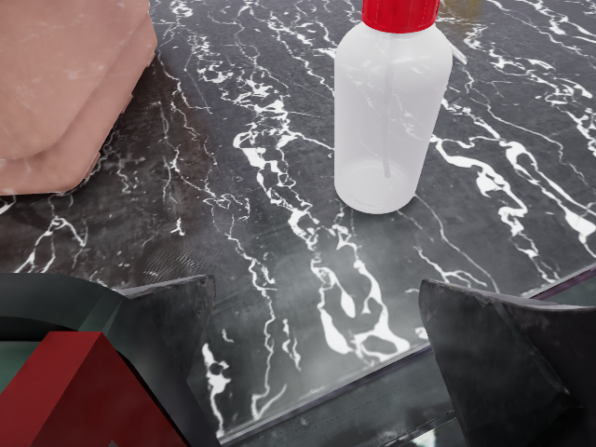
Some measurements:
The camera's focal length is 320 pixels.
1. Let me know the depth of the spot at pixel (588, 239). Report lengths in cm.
19.4 centimeters
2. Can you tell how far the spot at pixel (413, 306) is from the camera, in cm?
17.9 centimeters
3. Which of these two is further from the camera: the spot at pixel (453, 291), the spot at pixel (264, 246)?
the spot at pixel (264, 246)
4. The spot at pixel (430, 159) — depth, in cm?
24.9 centimeters
